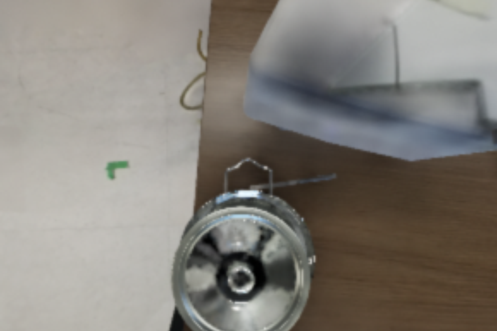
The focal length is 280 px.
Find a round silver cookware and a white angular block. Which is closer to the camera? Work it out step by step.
Round silver cookware: at (263, 290), depth ≈ 19.8 cm
White angular block: at (492, 28), depth ≈ 11.3 cm
Depths: 11.3 < 19.8
Closer: white angular block
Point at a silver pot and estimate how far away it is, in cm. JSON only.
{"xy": [304, 232], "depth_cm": 20.7}
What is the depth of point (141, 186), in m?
0.948
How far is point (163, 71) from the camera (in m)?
0.975
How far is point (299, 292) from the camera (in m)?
0.199
